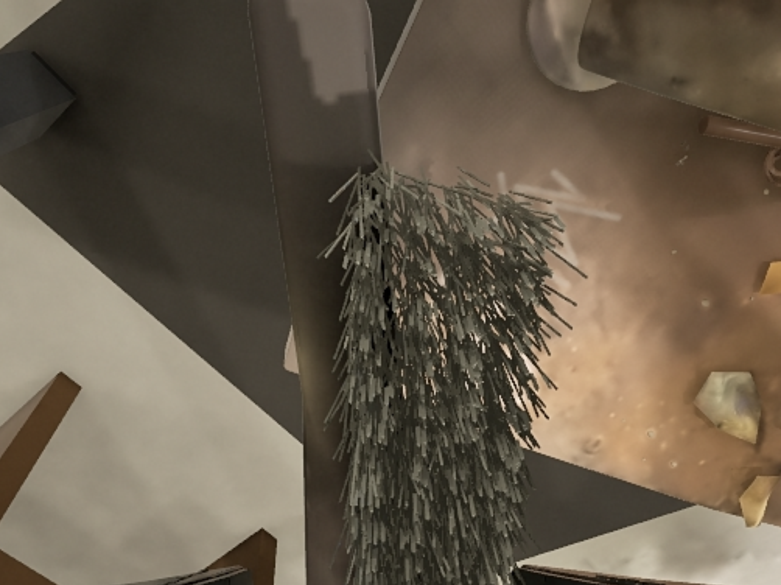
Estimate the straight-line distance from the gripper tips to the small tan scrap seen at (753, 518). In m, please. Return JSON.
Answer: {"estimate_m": 0.264}
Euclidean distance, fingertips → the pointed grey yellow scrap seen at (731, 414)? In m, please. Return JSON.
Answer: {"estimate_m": 0.227}
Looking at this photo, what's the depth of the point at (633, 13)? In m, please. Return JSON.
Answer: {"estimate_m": 0.180}
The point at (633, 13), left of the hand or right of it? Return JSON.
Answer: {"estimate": "right"}
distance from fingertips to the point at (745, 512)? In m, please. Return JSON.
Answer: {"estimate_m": 0.262}
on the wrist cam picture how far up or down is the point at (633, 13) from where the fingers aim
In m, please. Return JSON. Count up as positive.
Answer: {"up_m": 0.079}
